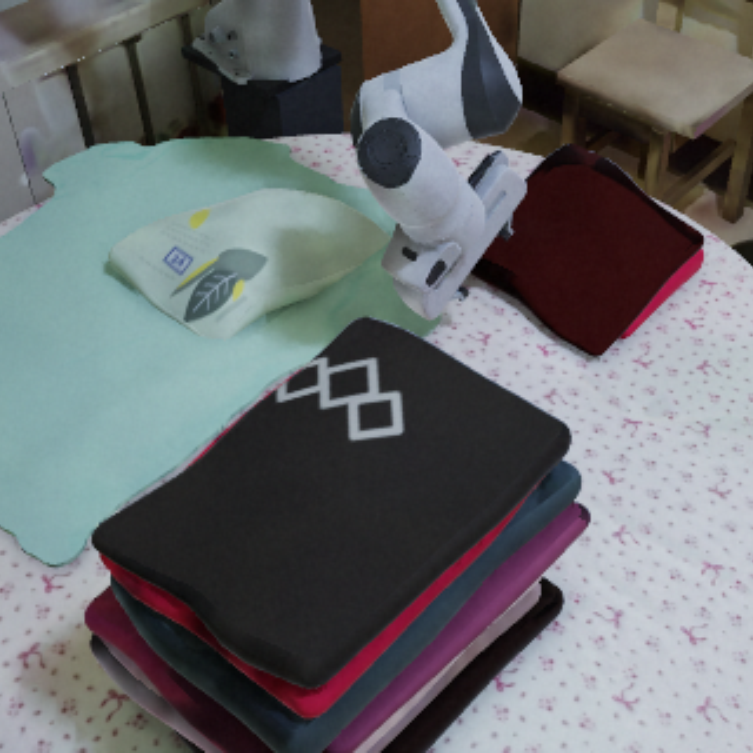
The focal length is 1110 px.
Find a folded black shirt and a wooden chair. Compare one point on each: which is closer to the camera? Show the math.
Folded black shirt: at (311, 471), depth ~ 91.4 cm
Wooden chair: at (688, 88), depth ~ 248.7 cm
Depths: 91.4 < 248.7
Closer to the camera: folded black shirt
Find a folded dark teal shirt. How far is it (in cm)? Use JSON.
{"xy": [530, 518], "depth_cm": 93.3}
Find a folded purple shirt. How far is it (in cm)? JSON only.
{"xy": [511, 575], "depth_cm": 93.5}
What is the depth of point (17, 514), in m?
1.149
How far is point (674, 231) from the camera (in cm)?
146.6
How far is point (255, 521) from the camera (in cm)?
88.3
